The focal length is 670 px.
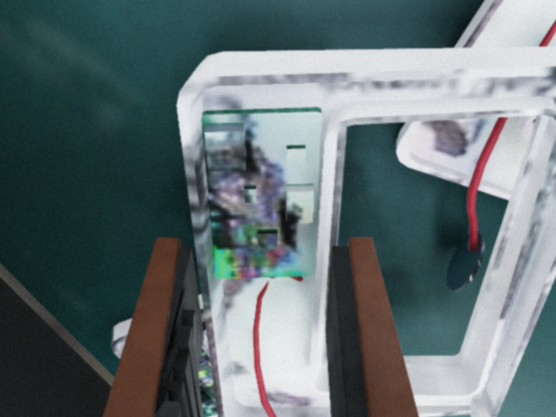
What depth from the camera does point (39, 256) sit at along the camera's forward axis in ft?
0.521

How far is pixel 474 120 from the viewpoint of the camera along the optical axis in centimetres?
14.0

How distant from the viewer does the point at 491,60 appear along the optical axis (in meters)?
0.098

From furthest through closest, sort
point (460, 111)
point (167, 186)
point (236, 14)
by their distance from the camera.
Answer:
point (167, 186) → point (236, 14) → point (460, 111)

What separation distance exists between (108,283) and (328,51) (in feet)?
0.304

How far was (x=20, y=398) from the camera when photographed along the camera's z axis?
26.16 inches

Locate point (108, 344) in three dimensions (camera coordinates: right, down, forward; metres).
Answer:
(-0.045, 0.037, 0.180)

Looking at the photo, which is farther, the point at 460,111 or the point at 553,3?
the point at 553,3

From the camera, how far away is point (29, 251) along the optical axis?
0.517 ft

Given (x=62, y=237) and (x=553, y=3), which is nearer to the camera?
(x=553, y=3)

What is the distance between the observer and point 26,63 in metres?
0.128

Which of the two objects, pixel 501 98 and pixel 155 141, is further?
pixel 155 141

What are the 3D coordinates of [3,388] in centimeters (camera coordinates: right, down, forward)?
(-26.6, 17.4, 65.2)

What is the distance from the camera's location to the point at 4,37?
12.4 cm

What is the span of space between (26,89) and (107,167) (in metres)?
0.023

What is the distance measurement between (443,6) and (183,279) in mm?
70

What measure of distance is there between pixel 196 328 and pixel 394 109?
5.6 centimetres

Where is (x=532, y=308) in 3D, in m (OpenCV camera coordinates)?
(0.049, 0.019, 0.130)

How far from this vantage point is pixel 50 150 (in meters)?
0.140

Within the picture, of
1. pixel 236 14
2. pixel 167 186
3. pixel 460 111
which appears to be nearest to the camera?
pixel 460 111

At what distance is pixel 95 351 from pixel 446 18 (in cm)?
12.3

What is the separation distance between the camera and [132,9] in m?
0.122

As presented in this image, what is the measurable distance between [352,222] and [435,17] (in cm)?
5.2
